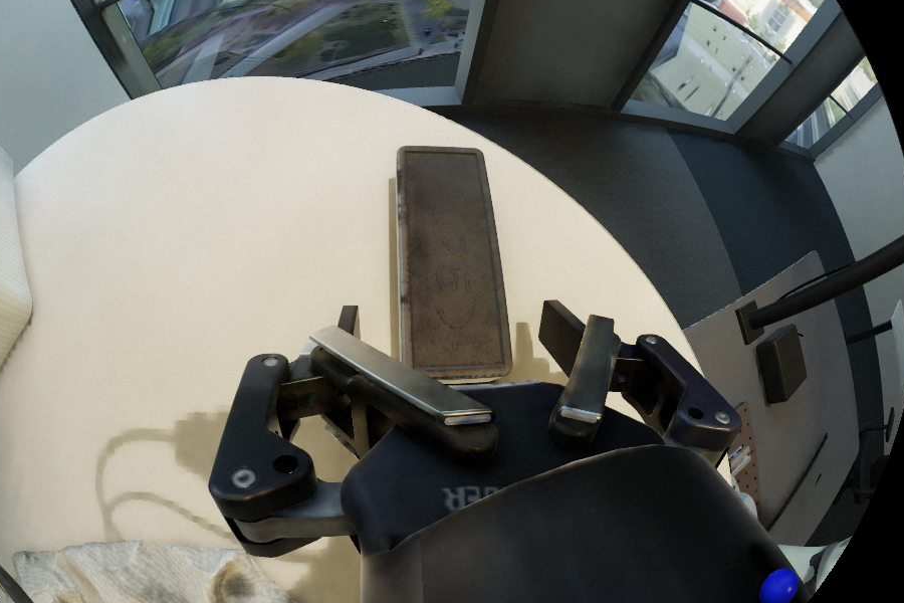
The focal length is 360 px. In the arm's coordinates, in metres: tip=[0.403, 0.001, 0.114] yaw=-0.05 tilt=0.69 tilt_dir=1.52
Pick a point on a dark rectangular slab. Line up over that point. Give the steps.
Dark rectangular slab: pixel (439, 205)
Where the gripper would land: (445, 318)
Error right in the picture ≈ -0.003 m
Error up in the picture ≈ 0.052 m
Picture right, in the arm's axes = (cos(yaw), sin(yaw)) = (cos(-0.05), sin(-0.05)) = (0.999, -0.050)
Picture up, in the arm's axes = (-sin(yaw), cos(yaw)) = (0.050, 0.999)
Move = error right * picture right + error up * picture up = -0.003 * (0.999, -0.050) + 0.052 * (0.050, 0.999) = (0.000, 0.052) m
Target = tip + move = (0.403, 0.001) + (0.000, 0.052) = (0.403, 0.053) m
Length of the move = sqrt(0.000^2 + 0.052^2) = 0.052 m
Already lined up (within 0.02 m)? 0.052 >= 0.02, so no
